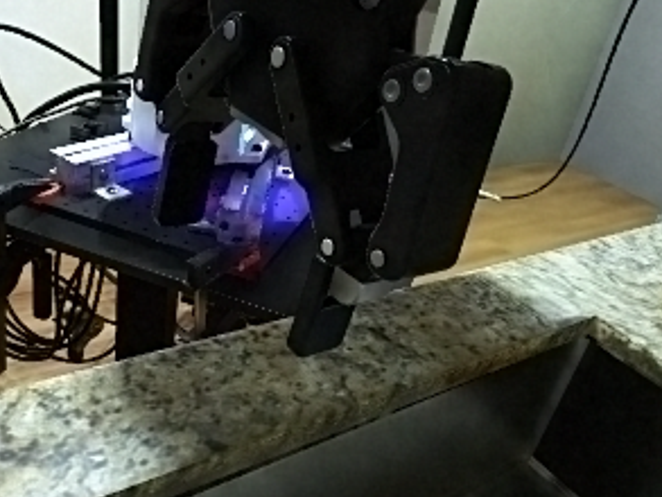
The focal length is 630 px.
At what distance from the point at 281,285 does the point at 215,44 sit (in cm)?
47.3

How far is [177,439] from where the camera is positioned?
0.304 metres

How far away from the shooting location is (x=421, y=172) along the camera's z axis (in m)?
0.159

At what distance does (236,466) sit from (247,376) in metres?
0.057

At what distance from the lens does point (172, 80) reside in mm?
251

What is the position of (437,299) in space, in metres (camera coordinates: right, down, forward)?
(0.078, 0.038, 0.470)

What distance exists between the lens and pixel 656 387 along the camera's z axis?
0.462m

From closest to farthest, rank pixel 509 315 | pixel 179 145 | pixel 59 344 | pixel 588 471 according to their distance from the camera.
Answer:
pixel 179 145, pixel 509 315, pixel 588 471, pixel 59 344

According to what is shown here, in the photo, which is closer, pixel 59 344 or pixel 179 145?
pixel 179 145

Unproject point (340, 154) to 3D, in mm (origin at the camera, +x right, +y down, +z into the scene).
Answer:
(2, -27, 186)

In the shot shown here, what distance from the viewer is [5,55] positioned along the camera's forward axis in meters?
1.775

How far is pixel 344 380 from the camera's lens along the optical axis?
1.208 ft

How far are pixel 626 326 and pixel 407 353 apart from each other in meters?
0.195

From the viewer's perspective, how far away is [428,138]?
156 millimetres

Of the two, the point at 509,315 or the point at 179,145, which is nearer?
the point at 179,145

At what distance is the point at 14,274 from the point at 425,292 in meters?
0.486

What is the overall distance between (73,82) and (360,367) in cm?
184.0

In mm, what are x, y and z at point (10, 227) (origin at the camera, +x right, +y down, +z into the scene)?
(-351, -23, 668)

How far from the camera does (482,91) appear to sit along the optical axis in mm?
158

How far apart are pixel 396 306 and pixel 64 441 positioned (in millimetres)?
243

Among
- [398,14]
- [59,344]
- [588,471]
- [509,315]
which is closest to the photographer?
[398,14]

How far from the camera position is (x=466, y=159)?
16.6cm
